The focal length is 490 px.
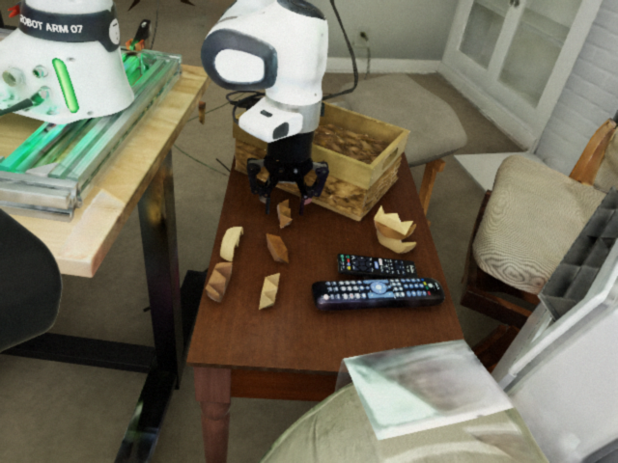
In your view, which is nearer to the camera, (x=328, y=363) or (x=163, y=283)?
(x=328, y=363)

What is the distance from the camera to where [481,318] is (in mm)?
1557

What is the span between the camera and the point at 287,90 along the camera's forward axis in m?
0.704

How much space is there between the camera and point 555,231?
114.9 cm

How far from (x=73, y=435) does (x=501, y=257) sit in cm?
104.4

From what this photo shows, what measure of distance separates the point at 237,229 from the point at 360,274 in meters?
0.221

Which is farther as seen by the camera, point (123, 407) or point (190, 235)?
point (190, 235)

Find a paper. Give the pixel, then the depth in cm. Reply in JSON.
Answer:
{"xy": [432, 369], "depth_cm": 51.1}

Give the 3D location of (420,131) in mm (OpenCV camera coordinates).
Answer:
(376, -337, 1638)

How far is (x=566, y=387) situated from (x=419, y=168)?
1825mm

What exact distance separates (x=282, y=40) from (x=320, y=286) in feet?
1.161

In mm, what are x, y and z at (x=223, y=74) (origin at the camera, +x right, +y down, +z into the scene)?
(-120, -220, 683)

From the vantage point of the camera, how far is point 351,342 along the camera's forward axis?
685 millimetres

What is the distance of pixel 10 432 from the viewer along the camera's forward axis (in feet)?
3.600

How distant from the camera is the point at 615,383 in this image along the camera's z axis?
18.90 inches

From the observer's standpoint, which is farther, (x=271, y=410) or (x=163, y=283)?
(x=271, y=410)

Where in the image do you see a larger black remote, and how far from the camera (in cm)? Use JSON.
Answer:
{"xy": [322, 300], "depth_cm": 70.9}

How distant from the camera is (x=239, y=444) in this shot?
1141mm

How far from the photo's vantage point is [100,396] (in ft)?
3.907
